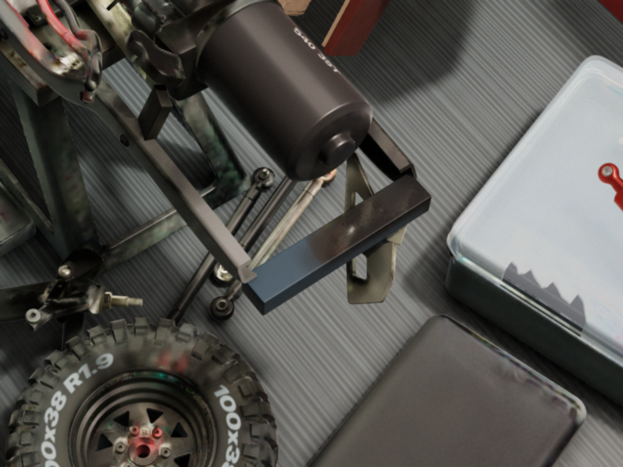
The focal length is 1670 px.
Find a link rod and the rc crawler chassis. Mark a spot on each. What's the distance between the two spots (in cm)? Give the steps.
Link rod: pixel (262, 179), depth: about 68.8 cm
Rc crawler chassis: pixel (219, 36), depth: about 53.3 cm
Gap in the image plane: about 4.2 cm
Depth gap = 68.8 - 53.3 = 15.5 cm
Straight-line distance = sqrt(gap in the image plane^2 + depth gap^2) = sqrt(4.2^2 + 15.5^2) = 16.1 cm
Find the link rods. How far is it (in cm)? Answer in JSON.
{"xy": [266, 211], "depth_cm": 67.9}
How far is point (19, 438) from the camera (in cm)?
58.8
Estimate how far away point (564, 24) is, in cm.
74.8
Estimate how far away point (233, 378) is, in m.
0.604
